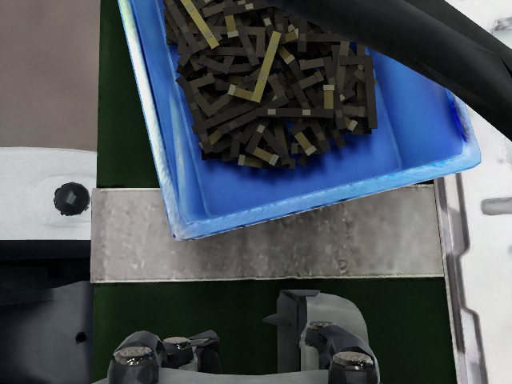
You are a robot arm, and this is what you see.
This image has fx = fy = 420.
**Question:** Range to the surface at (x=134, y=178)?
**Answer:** 232 mm

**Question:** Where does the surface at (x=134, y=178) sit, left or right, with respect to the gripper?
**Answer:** left

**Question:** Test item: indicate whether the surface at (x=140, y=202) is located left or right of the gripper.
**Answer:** left

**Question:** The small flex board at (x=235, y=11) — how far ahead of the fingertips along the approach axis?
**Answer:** 39 mm

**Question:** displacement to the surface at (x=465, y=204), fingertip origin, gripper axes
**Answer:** right 112 mm, up 66 mm and forward 45 mm

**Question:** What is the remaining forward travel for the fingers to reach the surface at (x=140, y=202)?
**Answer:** 58 mm

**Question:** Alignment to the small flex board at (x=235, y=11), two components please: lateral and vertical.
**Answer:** left 7 mm and up 168 mm

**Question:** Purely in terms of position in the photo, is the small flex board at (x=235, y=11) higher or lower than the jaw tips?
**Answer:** higher

